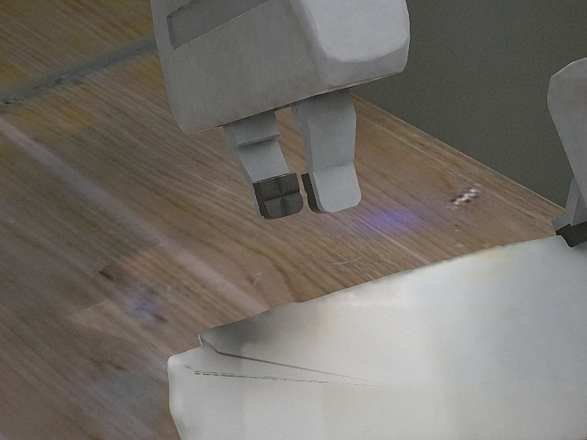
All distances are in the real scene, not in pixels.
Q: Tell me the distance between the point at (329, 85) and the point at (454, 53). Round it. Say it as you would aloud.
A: One hundred twenty-six centimetres
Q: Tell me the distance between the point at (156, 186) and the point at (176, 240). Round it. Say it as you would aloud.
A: Seven centimetres
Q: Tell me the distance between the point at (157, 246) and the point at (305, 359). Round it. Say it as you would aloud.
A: Thirty-six centimetres
